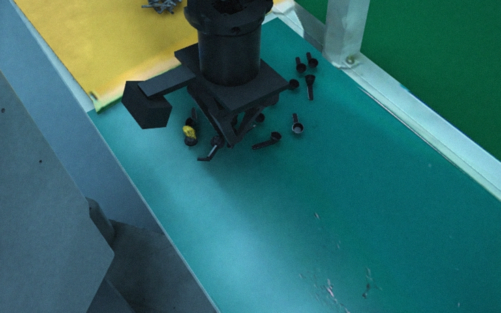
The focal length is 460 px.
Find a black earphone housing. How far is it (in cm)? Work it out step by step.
Pixel: (218, 144)
Edge pixels: (204, 161), (221, 136)
Size in pixels = √((221 - 204)² + (161 - 136)²) = 30 px
Real size ≈ 3.5 cm
Distance from the camera = focal length × real size / size in pixels = 460 × 3.5 / 30 = 53.7 cm
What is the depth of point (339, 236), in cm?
46.4
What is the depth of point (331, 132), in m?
0.541
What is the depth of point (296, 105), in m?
0.567
